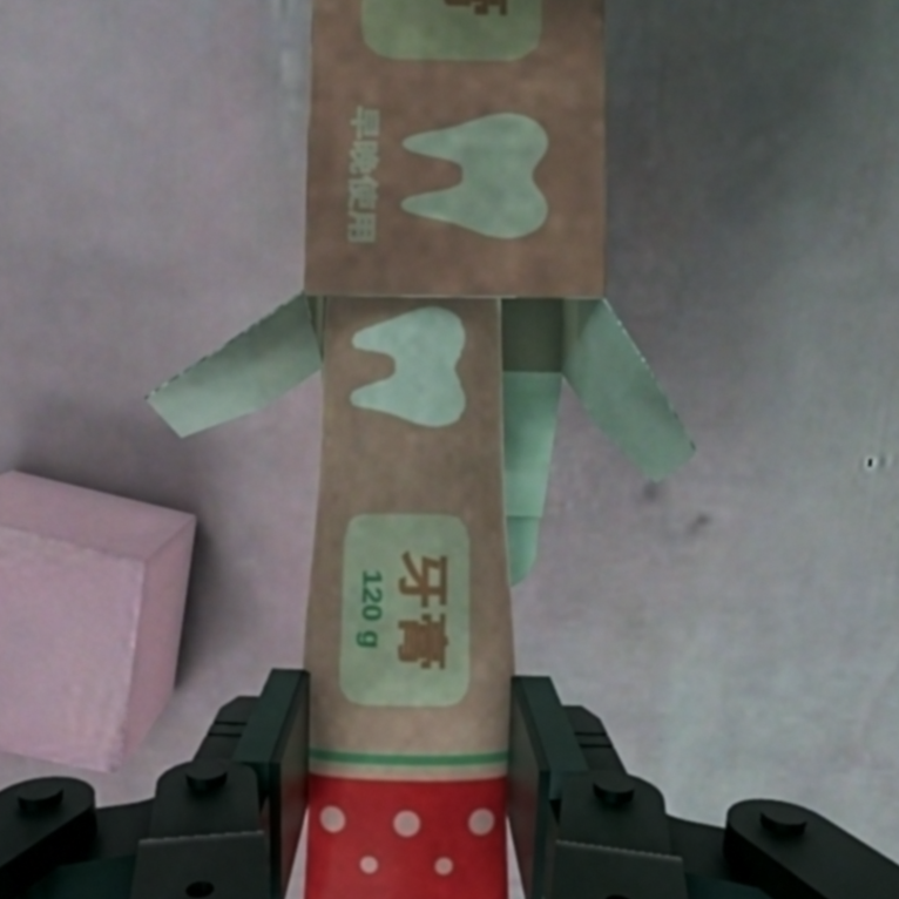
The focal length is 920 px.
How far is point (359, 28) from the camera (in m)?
0.144
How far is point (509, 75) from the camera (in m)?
0.143
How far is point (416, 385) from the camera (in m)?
0.144
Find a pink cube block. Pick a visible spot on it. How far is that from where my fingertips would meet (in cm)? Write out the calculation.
Where the fingertips would meet: pixel (408, 741), depth ~ 15.1 cm
Pink cube block: pixel (79, 587), depth ~ 27.2 cm
Ahead = object depth - fingertip depth = 27.2 - 15.1 = 12.1 cm
Right of the fingertips ~ -9.5 cm
Down from the fingertips ~ -2.0 cm
Straight-line distance = sqrt(ahead**2 + right**2 + down**2) = sqrt(12.1**2 + (-9.5)**2 + (-2.0)**2) = 15.5 cm
